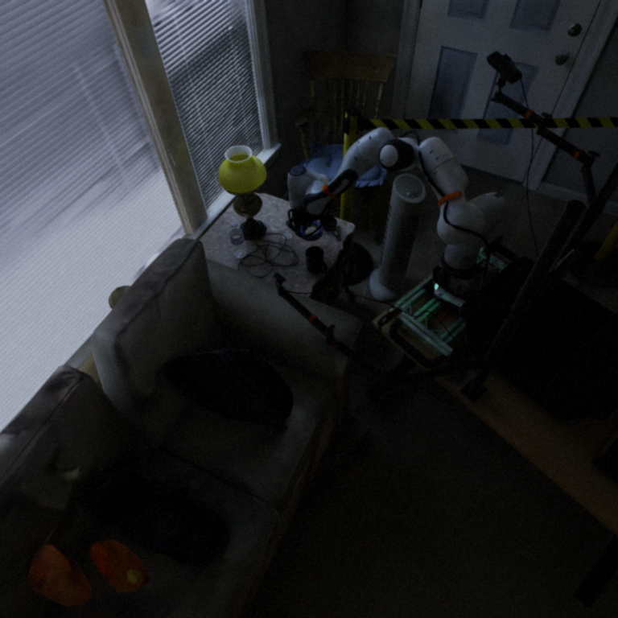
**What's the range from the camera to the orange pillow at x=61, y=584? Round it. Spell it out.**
One hundred twenty-six centimetres

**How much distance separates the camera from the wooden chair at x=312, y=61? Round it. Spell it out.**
Two hundred sixty-two centimetres

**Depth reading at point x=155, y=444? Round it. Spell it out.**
One hundred seventy-three centimetres

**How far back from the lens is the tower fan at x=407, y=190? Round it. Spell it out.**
Two hundred eighteen centimetres

